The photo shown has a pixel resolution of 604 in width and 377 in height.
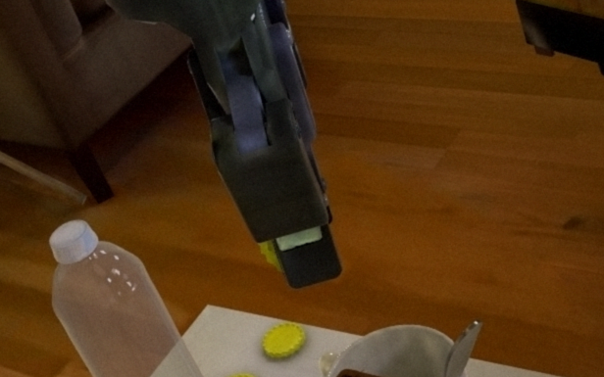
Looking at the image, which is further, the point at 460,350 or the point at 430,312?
the point at 430,312

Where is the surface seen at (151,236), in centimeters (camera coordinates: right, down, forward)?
(-27.5, 8.8, 220.0)

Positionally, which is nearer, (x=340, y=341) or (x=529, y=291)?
(x=340, y=341)

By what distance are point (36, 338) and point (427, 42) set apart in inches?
37.87

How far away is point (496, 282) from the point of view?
1806 mm

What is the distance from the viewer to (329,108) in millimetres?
2348

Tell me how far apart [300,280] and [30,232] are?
6.433ft

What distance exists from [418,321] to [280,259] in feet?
4.462

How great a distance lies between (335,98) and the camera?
237.0 cm

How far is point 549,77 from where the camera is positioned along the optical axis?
218.5 cm

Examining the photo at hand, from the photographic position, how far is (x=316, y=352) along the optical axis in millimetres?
877

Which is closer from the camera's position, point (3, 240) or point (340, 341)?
point (340, 341)

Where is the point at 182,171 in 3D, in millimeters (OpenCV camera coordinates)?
(-231, -32, 2341)

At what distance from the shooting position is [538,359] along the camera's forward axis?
5.438 feet

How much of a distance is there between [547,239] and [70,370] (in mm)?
792

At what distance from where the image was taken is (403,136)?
7.182ft

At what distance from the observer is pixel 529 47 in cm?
228.5
